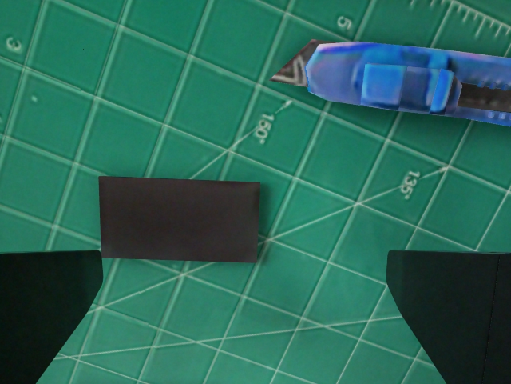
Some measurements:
[request] In which lateral direction, left or right, does the blue utility knife at pixel <412, 74> sit relative to the gripper?
[reply] right
[request] Move the end effector until it points at the point at <377, 131> — how far in each direction, sideways and vertical? I need it in centimetres.
[reply] right by 4.7 centimetres, up by 3.6 centimetres
[request] Is the point at <481, 204> left or right of the robot hand?
[reply] right
[request] Which way, and how far, should the hand shift sideways to be centered on the point at <41, 171>? I need it in centimetres.
[reply] left by 7.4 centimetres
[request] Say whether I should move up or down, in my camera's view, to point at the blue utility knife at pixel <412, 74>.
[reply] up
[request] How much more must the gripper move forward for its fingers to be level with the blue utility knife at pixel <412, 74>? I need it in centimetres.
[reply] about 2.2 centimetres
